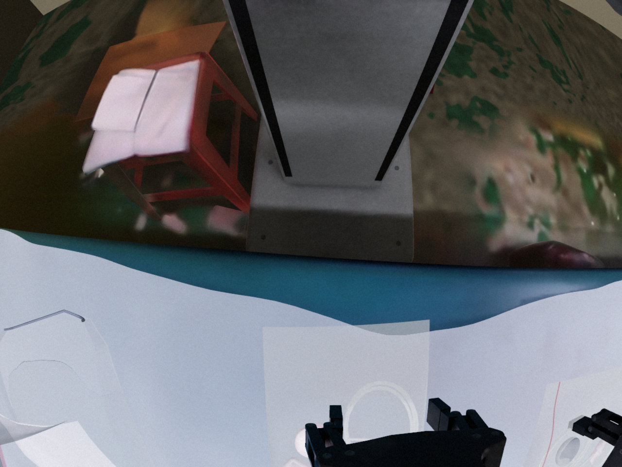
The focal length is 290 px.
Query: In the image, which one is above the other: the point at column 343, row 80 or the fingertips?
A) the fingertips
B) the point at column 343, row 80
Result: B)
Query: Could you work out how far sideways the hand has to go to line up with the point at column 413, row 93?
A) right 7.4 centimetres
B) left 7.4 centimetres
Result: A)
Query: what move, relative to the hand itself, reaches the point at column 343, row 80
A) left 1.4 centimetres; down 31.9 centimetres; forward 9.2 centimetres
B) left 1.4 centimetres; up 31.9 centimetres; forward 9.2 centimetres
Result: B)
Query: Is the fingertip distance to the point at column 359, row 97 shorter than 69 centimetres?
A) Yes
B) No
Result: A)
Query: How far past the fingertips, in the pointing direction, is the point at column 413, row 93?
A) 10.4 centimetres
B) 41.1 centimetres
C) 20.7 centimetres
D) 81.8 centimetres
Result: A)
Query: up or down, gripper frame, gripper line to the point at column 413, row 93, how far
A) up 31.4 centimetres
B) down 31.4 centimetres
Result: A)
